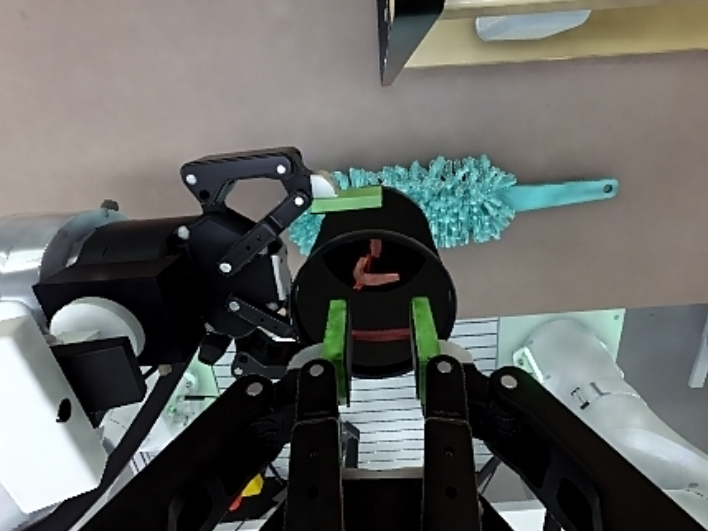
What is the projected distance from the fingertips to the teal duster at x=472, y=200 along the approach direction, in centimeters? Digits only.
23.9
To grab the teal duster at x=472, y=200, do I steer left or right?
right
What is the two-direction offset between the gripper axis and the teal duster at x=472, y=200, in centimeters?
10.3 to the right and 2.7 down
